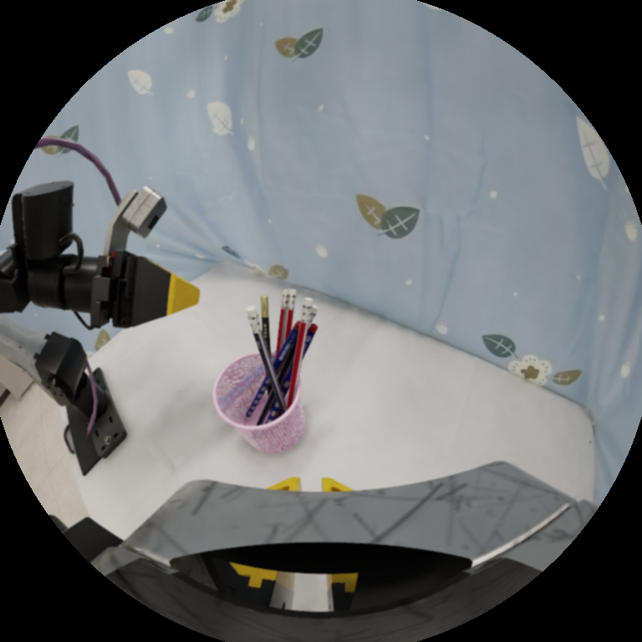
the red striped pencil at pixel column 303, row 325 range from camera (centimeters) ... 18.1
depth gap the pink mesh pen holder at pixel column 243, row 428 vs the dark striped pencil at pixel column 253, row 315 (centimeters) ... 2.6
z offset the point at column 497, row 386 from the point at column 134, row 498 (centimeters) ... 12.0
